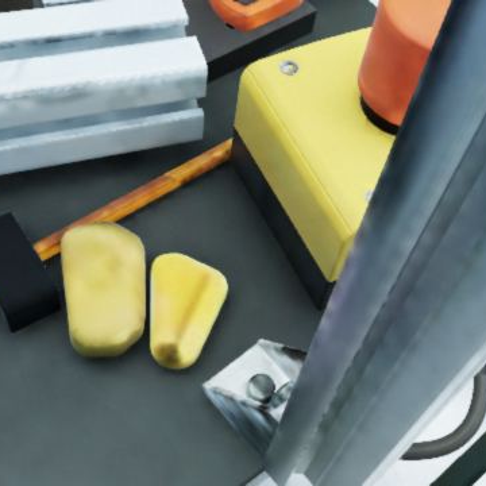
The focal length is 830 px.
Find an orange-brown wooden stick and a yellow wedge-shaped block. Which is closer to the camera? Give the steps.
Orange-brown wooden stick: pixel (201, 161), depth ≈ 31.4 cm
Yellow wedge-shaped block: pixel (181, 278), depth ≈ 28.0 cm
Comparison: 28.0 < 31.4
Closer: yellow wedge-shaped block
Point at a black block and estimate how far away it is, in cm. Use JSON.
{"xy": [2, 238], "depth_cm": 27.1}
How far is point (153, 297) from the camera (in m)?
0.28
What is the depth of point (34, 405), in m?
0.26
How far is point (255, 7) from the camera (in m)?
0.34
